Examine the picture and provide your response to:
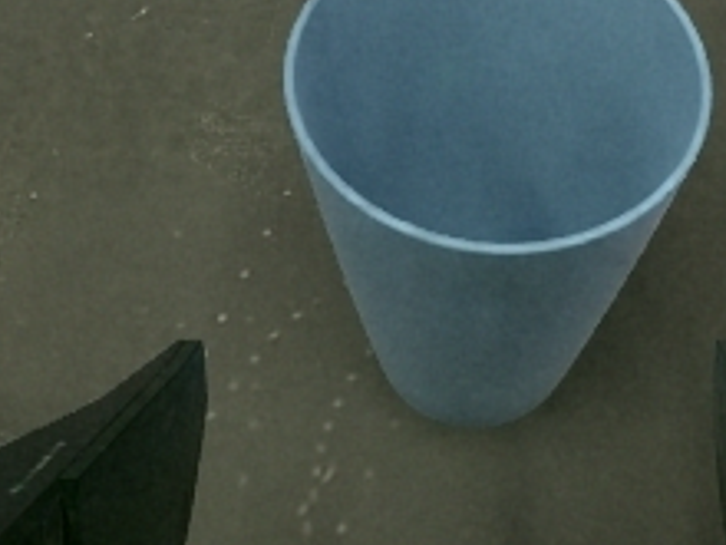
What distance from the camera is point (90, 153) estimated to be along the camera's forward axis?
1.201ft

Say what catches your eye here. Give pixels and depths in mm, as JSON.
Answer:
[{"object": "blue cup", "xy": [516, 77], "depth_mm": 277}]

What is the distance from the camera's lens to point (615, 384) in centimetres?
31.9

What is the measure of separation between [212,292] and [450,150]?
0.285ft

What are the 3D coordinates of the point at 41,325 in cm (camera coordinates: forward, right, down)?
(33.8, -9.1, 1.4)

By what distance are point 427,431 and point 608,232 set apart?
0.424 ft

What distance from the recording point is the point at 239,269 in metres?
0.34

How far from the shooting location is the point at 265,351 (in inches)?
12.99

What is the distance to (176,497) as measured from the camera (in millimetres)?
190

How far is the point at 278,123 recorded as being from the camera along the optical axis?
1.210 ft

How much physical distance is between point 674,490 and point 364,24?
154mm

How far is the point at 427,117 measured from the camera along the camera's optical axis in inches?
11.33

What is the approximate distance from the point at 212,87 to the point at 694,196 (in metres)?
0.16

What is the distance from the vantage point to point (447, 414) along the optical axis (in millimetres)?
305

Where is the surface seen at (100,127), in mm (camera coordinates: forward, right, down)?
(371, -83, -47)
